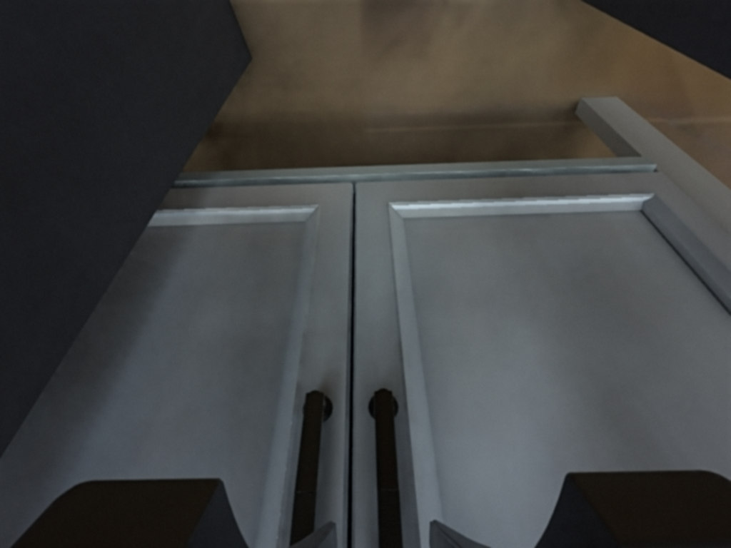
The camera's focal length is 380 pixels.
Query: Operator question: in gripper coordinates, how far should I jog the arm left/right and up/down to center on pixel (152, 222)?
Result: left: 0.211m, up: 0.075m
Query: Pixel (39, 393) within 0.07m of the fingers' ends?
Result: no
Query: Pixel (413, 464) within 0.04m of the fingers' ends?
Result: no
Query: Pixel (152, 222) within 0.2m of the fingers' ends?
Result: no
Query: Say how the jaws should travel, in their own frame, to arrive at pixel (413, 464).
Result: right: 0.018m, down: 0.020m, forward: 0.053m
